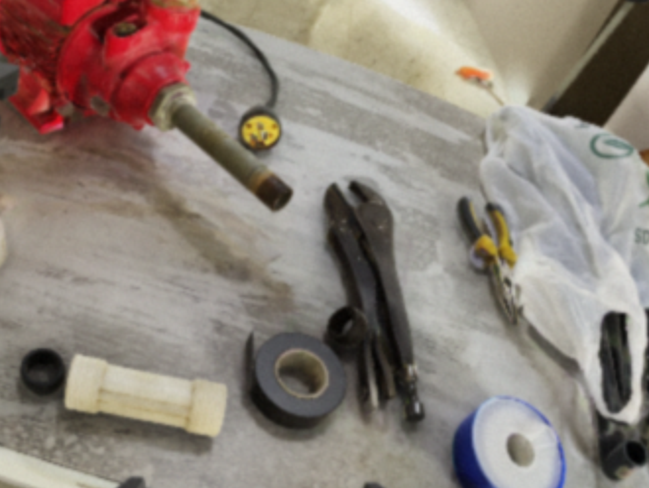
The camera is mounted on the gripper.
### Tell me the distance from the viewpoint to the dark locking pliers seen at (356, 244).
44.4cm

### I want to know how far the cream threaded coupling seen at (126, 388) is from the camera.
27.6cm

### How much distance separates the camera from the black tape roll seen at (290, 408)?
31.6cm

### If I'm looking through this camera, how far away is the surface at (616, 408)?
42.1cm

